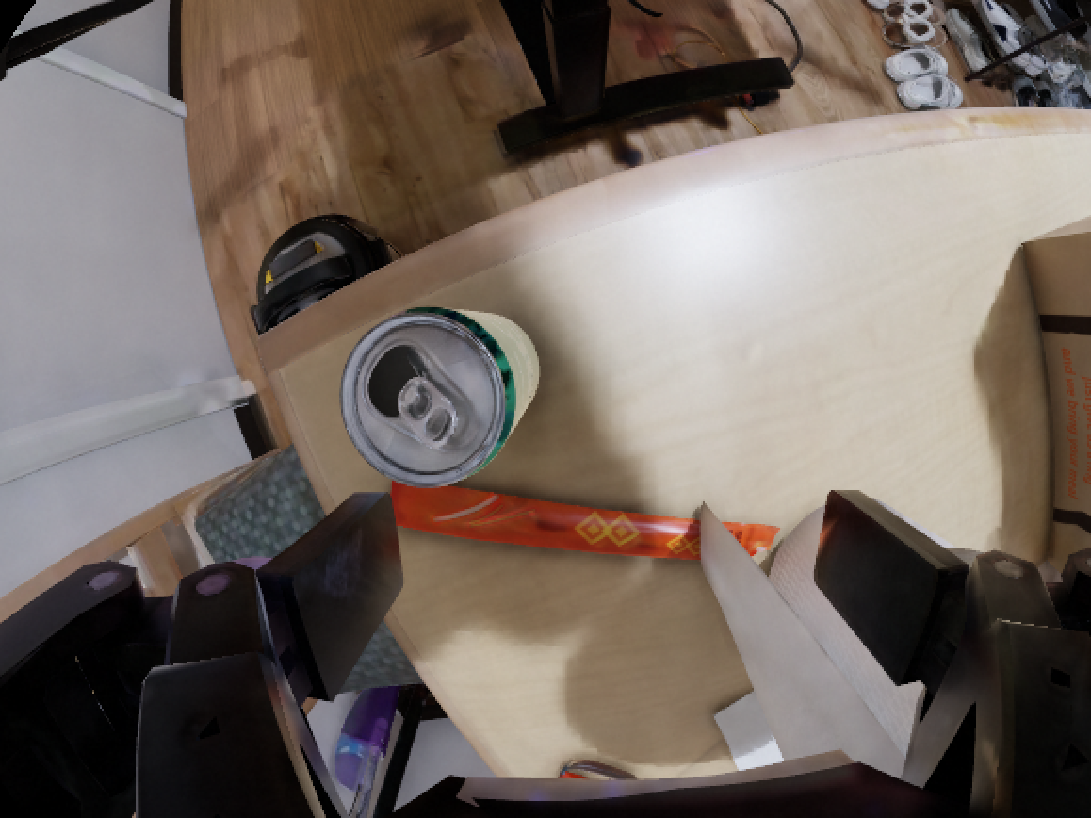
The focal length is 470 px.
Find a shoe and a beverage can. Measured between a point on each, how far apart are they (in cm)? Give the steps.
Shoe: at (973, 55), depth ≈ 75.2 cm
Beverage can: at (400, 374), depth ≈ 19.0 cm
Offset in the image plane ≈ 164.0 cm
Depth offset = 75.2 - 19.0 = 56.2 cm
Distance = sqrt(offset in the image plane^2 + depth offset^2) = sqrt(164.0^2 + 56.2^2) = 173.4 cm
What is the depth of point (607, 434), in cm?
24.4
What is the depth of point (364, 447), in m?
0.139
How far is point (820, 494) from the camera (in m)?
0.252
